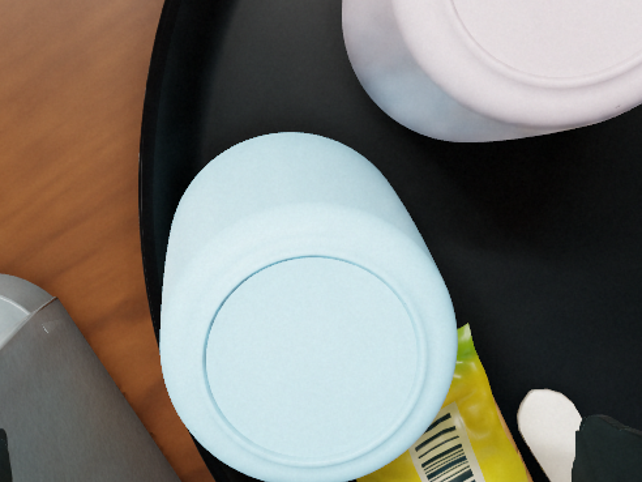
How much farther the surface at (231, 110) is than the light blue cup at (337, 269) from the camera: 3.3 inches.
The distance from the camera to the surface at (187, 449) minus the distance to the surface at (290, 30) comes out to 1.5 inches.
For the surface at (368, 455) versus the surface at (373, 52), the deeper object is the surface at (373, 52).
